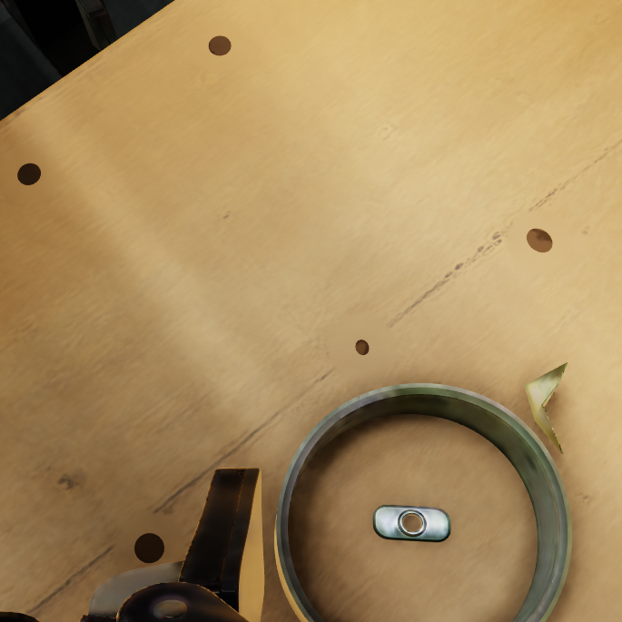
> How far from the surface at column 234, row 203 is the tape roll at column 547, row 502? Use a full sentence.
In the real scene, the tape roll at column 547, row 502 and the surface at column 234, row 203 are separated by 138 millimetres, point to point.
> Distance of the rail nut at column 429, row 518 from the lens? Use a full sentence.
From the viewpoint of this photo, the rail nut at column 429, row 518 is 295 millimetres away.
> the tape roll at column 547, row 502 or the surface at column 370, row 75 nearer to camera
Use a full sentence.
Comparing the tape roll at column 547, row 502 and the surface at column 370, row 75, the smaller distance from the camera belongs to the tape roll at column 547, row 502.
